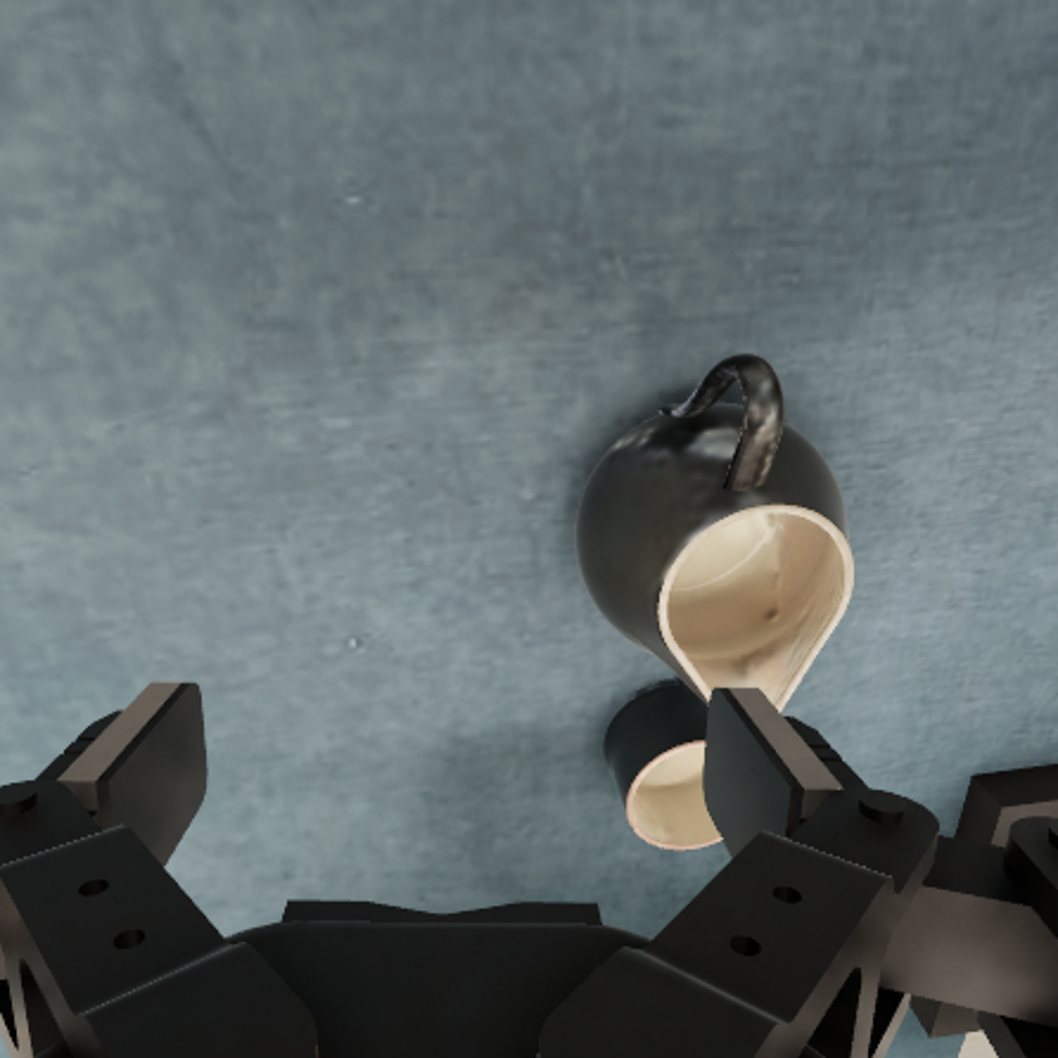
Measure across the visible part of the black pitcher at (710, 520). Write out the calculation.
Real span ≈ 9.3 cm
Edge pixels: (638, 427), (814, 656)
Span in the image = sqrt((814 - 638)^2 + (656 - 427)^2) = 289 px
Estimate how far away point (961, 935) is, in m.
0.094
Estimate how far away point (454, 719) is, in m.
0.360
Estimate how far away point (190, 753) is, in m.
0.140
